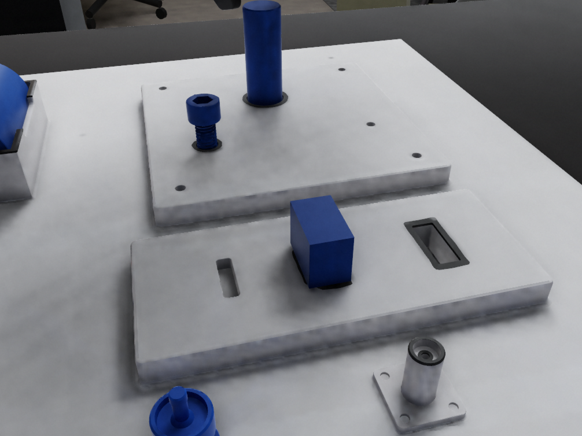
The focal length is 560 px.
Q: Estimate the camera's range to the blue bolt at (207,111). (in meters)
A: 0.210 m
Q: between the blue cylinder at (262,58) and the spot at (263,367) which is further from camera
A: The blue cylinder at (262,58)
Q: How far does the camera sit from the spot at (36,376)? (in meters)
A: 0.144 m
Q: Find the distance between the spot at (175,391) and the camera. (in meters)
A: 0.114 m
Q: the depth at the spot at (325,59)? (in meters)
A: 0.320 m
